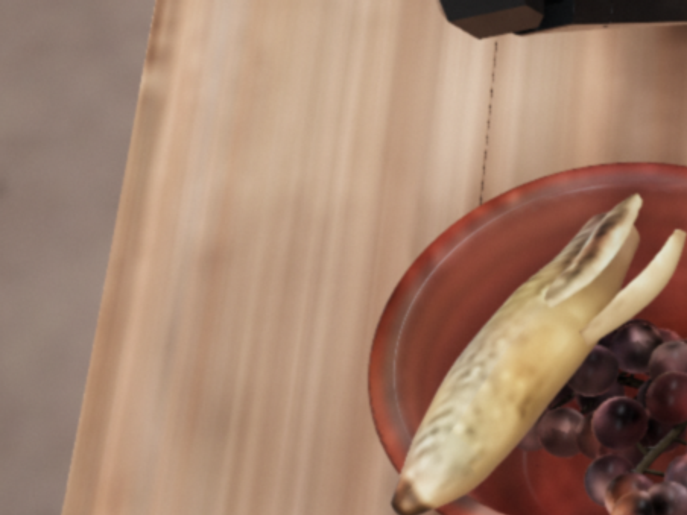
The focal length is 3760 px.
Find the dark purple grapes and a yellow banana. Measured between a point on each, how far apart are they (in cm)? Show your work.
Dark purple grapes: pixel (617, 421), depth ≈ 122.6 cm
Yellow banana: pixel (462, 406), depth ≈ 122.8 cm
Gap in the image plane ≈ 5.1 cm
Depth gap = 122.8 − 122.6 = 0.2 cm
Total distance = √(gap in the image plane² + depth gap²) = √(5.1² + 0.2²) = 5.1 cm
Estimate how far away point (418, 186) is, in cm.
141.3
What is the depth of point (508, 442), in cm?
123.3
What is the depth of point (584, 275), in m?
1.26
